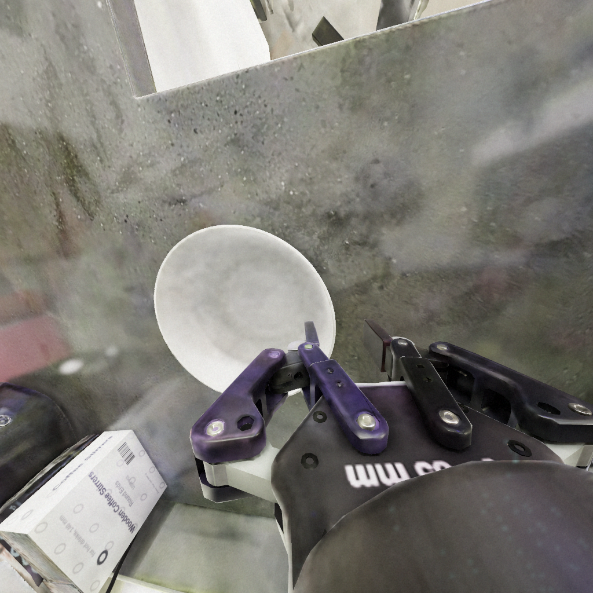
By my estimate, the white printed box near x=102, y=501 is 33.1 centimetres from the camera.
Between the surface at x=583, y=49 and the surface at x=174, y=569, the more distant from the lens is the surface at x=174, y=569.
Seen from the camera, the surface at x=145, y=172 lies at a depth of 23.8 centimetres.
The surface at x=428, y=169 sits 19.1 centimetres from the camera.
